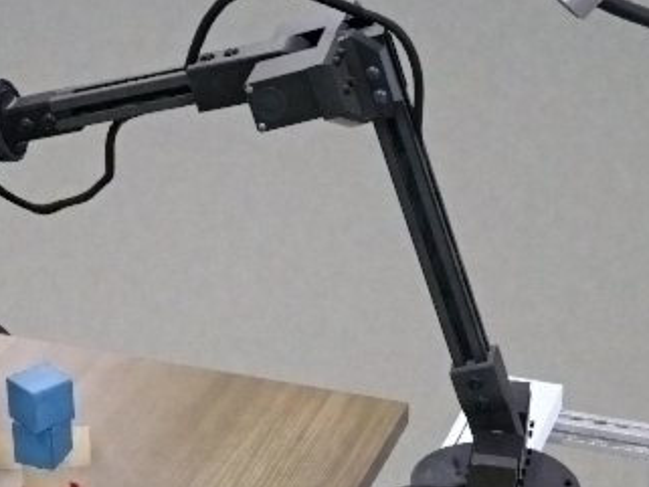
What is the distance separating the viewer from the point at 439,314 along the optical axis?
119.6 cm

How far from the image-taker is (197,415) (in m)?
1.483

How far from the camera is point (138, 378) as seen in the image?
1.531m

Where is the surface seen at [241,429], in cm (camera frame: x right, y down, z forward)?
(-5.8, 13.1, 146.6)

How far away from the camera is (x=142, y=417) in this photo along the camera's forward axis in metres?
1.480

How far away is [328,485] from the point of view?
1399 millimetres

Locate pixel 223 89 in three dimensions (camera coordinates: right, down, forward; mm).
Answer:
(-56, -85, 1158)

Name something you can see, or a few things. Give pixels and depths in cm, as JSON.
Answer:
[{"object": "blue cube", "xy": [45, 397], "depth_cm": 126.1}]

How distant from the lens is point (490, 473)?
118.6 cm

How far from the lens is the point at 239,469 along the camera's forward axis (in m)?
1.417

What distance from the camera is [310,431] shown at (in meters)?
1.464
